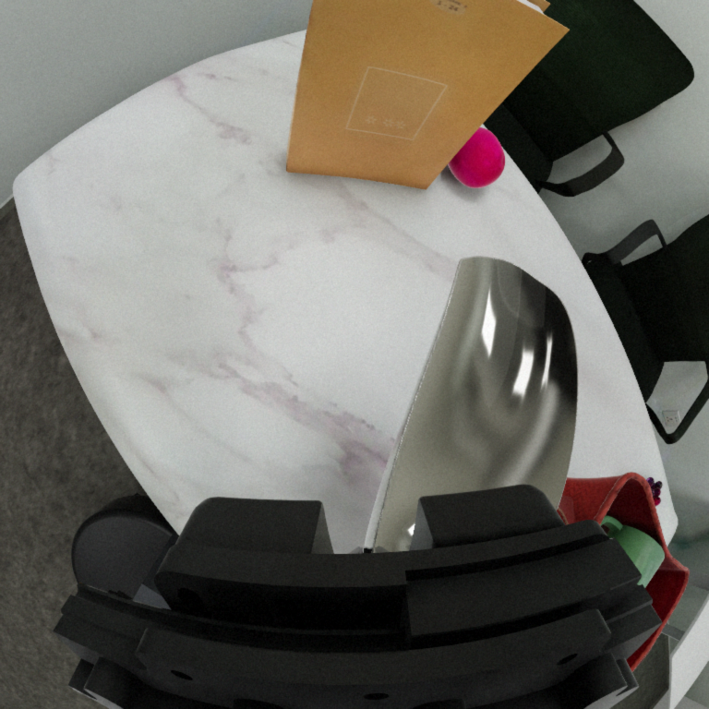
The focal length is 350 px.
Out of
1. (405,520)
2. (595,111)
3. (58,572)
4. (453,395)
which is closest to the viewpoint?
(453,395)

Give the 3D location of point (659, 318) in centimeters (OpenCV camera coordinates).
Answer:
(96.7, -11.3, 81.5)

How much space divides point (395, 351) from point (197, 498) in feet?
0.844

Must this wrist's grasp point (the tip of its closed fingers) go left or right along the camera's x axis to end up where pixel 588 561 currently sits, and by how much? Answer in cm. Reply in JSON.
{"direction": "right", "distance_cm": 2.2}

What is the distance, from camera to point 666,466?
1.186m

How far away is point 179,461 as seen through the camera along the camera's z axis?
30.8 cm

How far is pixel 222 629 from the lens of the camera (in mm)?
32

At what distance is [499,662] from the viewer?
0.069 ft

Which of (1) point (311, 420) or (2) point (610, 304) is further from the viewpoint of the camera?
(2) point (610, 304)

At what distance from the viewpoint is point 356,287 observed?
36.7 centimetres

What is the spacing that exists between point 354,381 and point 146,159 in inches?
14.17

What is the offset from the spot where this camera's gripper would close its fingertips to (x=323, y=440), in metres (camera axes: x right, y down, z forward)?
(-0.037, -0.003, 0.203)

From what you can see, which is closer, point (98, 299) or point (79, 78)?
point (98, 299)

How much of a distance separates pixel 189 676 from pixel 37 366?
4.365ft

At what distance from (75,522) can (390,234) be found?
1.282m

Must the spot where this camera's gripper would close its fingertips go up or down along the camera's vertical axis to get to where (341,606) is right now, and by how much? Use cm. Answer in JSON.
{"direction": "up", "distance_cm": 5.8}

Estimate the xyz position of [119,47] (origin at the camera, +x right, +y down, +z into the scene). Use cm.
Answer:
(-75.8, -99.0, 63.5)

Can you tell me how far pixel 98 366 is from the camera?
0.973 feet

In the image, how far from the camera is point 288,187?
0.359 m

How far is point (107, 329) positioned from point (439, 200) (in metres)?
0.412

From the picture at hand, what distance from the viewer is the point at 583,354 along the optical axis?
44.3 cm

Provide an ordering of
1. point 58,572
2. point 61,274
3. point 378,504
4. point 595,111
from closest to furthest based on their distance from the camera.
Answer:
point 378,504 < point 61,274 < point 595,111 < point 58,572

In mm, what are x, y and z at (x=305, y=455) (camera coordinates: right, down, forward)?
(-49, 101, 338)

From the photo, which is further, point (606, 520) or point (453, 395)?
point (606, 520)

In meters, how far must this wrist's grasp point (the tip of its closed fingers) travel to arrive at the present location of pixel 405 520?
0.045

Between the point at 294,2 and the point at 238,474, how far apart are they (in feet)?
5.211

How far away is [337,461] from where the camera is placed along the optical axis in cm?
34.5
